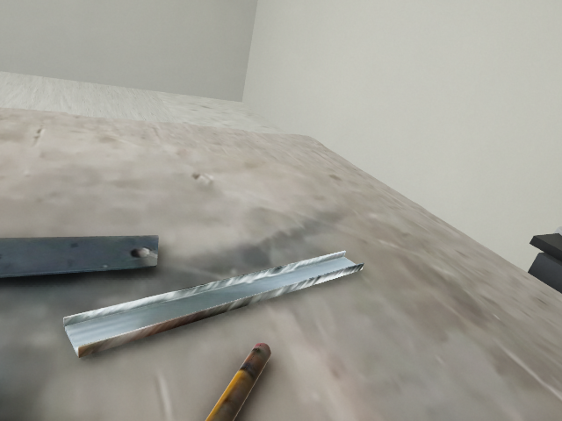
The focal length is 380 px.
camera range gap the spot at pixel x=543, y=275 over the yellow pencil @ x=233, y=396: 208 millimetres
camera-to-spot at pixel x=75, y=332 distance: 156 millimetres
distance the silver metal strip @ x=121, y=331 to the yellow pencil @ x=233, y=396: 59 millimetres
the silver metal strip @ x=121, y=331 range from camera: 162 millimetres
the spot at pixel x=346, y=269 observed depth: 237 millimetres
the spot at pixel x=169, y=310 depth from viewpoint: 179 millimetres
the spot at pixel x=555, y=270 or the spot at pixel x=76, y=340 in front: the spot at pixel x=76, y=340
